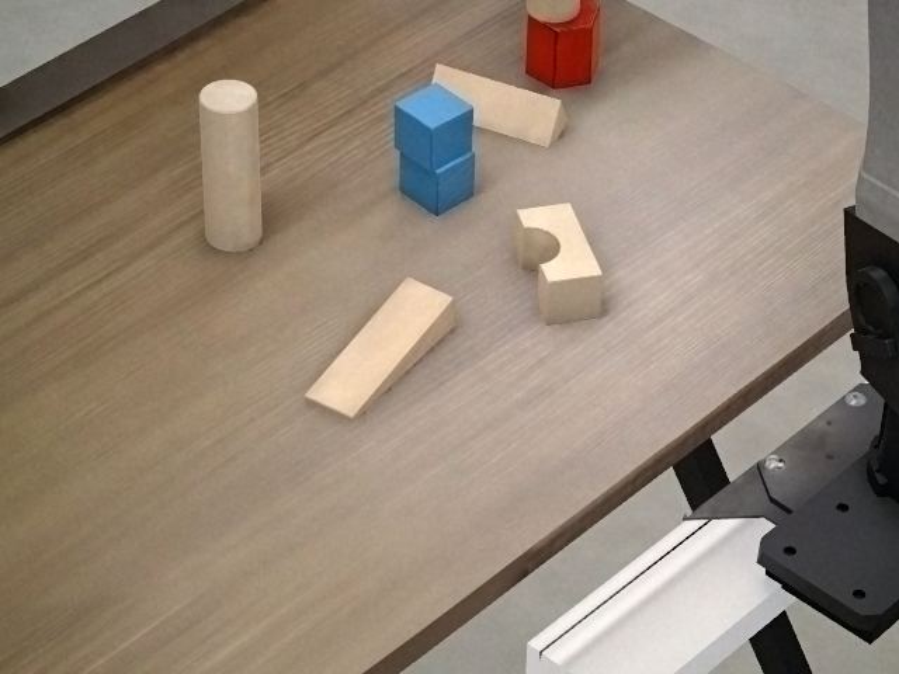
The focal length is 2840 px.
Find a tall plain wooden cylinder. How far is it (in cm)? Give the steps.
Pixel: (231, 174)
Edge pixels: (202, 167), (259, 164)
Apparent size = sqrt((259 - 202)**2 + (167 - 164)**2) = 57 px
Real size ~ 2.9 cm
Depth = focal length * real size / apparent size = 2840 * 2.9 / 57 = 144.5 cm
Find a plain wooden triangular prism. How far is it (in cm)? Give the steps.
Pixel: (541, 127)
Edge pixels: (490, 130), (504, 84)
Apparent size = sqrt((504 - 490)**2 + (130 - 84)**2) = 48 px
Real size ~ 2.7 cm
Depth = focal length * real size / apparent size = 2840 * 2.7 / 48 = 159.8 cm
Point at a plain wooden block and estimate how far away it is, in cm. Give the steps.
Pixel: (364, 369)
Edge pixels: (359, 332), (404, 371)
Apparent size = sqrt((404 - 359)**2 + (371 - 332)**2) = 60 px
Real size ~ 3.1 cm
Depth = focal length * real size / apparent size = 2840 * 3.1 / 60 = 146.7 cm
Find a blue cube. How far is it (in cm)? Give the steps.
Pixel: (433, 108)
Edge pixels: (394, 147), (473, 107)
Apparent size = sqrt((473 - 394)**2 + (147 - 107)**2) = 89 px
Real size ~ 4.9 cm
Depth = focal length * real size / apparent size = 2840 * 4.9 / 89 = 156.4 cm
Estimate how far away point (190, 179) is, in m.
1.522
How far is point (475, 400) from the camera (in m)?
1.395
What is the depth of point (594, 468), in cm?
136.1
